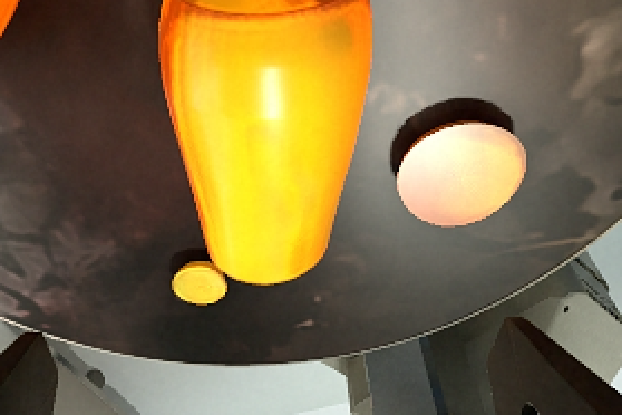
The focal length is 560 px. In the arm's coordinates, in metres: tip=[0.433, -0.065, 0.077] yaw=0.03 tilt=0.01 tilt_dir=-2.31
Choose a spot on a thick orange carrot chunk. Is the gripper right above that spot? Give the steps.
Thick orange carrot chunk: pixel (286, 123)
Where the gripper would land: (270, 166)
Error right in the image ~ 0.003 m
Error up in the image ~ 0.014 m
Image right, in the arm's axes = (cos(yaw), sin(yaw)) = (cos(0.03), sin(0.03)) = (1.000, 0.030)
Image up, in the arm's axes = (-sin(yaw), cos(yaw)) = (-0.030, 1.000)
Move = error right * image right + error up * image up = 0.003 * (1.000, 0.030) + 0.014 * (-0.030, 1.000) = (0.003, 0.014) m
New position = tip + move = (0.433, -0.065) + (0.003, 0.014) = (0.436, -0.051) m
Distance to move = sqrt(0.003**2 + 0.014**2) = 0.014 m
Lined up (within 0.02 m)? 0.014 < 0.02, so yes
